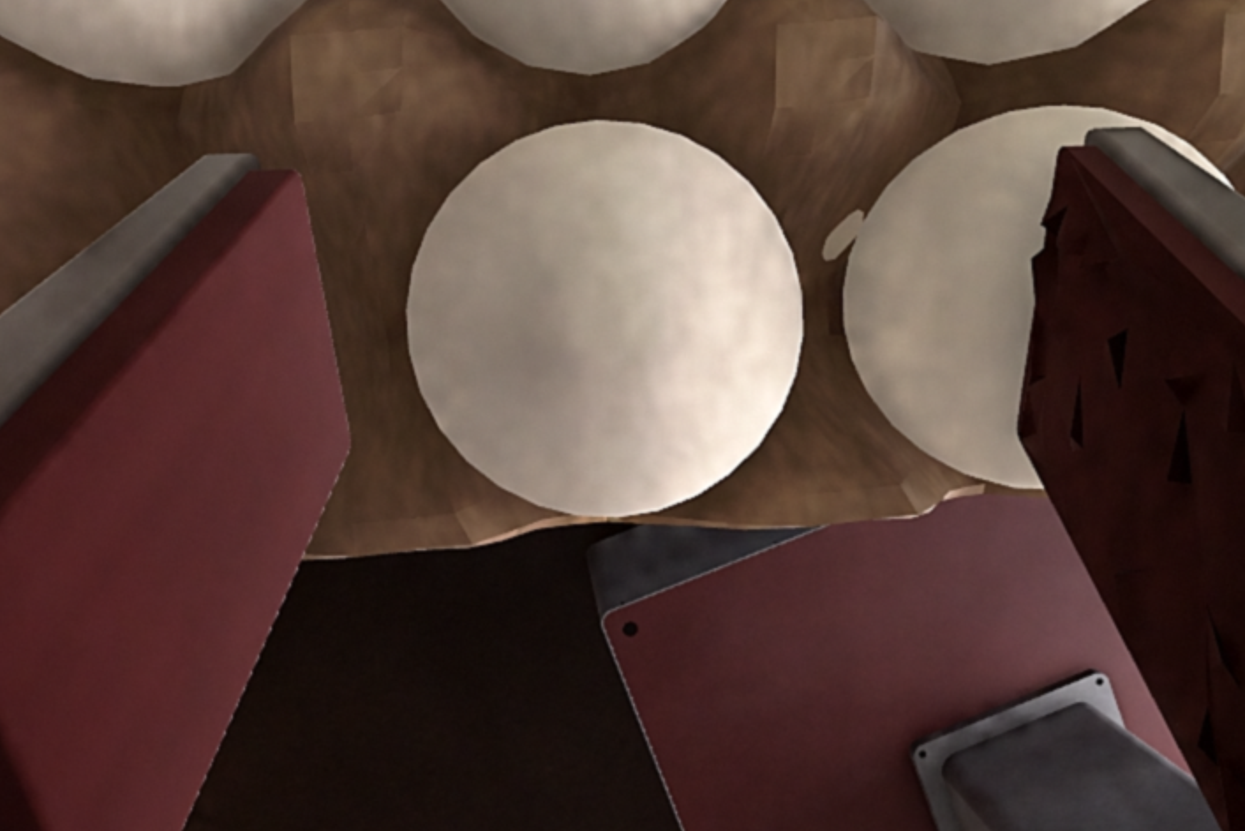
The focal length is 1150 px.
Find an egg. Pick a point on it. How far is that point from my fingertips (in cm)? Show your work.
Where the fingertips would meet: pixel (671, 305), depth ≈ 7.8 cm
Egg: pixel (635, 290), depth ≈ 10.1 cm
Ahead = object depth - fingertip depth = 10.1 - 7.8 = 2.3 cm
Right of the fingertips ≈ -0.2 cm
Down from the fingertips ≈ -0.3 cm
Distance = sqrt(ahead^2 + right^2 + down^2) = sqrt(2.3^2 + (-0.2)^2 + (-0.3)^2) = 2.3 cm
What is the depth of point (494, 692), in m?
1.230
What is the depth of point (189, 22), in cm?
11.5
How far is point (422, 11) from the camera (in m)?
0.123
